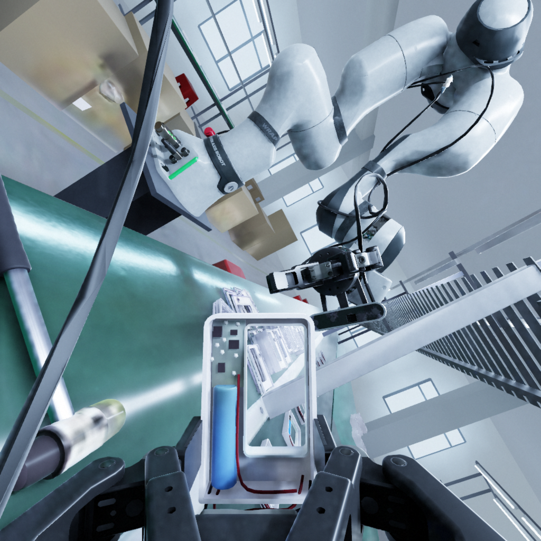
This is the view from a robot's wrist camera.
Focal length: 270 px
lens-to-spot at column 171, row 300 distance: 40.2 centimetres.
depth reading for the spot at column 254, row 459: 15.2 centimetres.
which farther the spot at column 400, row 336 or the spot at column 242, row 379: The spot at column 400, row 336.
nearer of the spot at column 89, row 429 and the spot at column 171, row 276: The spot at column 89, row 429.
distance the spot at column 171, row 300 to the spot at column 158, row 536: 36.0 centimetres.
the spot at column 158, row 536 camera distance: 6.5 centimetres.
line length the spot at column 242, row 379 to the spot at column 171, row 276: 32.1 centimetres.
